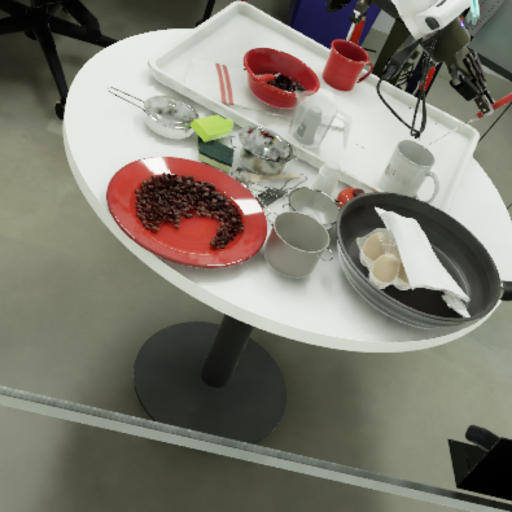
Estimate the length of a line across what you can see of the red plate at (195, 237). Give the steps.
Physical span ~ 25.8 cm
Edges: (107, 186), (265, 238)
Span in the image = sqrt((265 - 107)**2 + (238 - 186)**2) = 166 px
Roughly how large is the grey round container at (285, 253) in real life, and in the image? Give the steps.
Physical span ~ 11.0 cm
Edges: (298, 212), (298, 277)
Span in the image = 277 - 212 = 65 px
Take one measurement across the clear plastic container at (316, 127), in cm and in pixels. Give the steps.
Physical span ~ 10.4 cm
Edges: (317, 147), (325, 94)
Span in the image = sqrt((325 - 317)**2 + (147 - 94)**2) = 54 px
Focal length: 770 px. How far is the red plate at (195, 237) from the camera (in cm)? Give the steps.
Depth = focal length * physical span / span in the image = 770 * 25.8 / 166 = 119.7 cm
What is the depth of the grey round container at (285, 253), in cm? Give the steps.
Depth = focal length * physical span / span in the image = 770 * 11.0 / 65 = 130.3 cm
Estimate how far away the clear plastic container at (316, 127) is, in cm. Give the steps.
Depth = focal length * physical span / span in the image = 770 * 10.4 / 54 = 148.3 cm
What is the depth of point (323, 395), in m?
2.09
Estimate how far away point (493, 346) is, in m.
2.51
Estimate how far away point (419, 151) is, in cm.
150.5
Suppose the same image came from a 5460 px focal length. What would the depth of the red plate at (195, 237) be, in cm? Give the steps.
Depth = focal length * physical span / span in the image = 5460 * 25.8 / 166 = 848.6 cm
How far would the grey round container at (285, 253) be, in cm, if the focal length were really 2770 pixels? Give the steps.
Depth = focal length * physical span / span in the image = 2770 * 11.0 / 65 = 468.8 cm
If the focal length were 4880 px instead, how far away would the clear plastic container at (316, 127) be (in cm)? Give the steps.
Depth = focal length * physical span / span in the image = 4880 * 10.4 / 54 = 939.9 cm
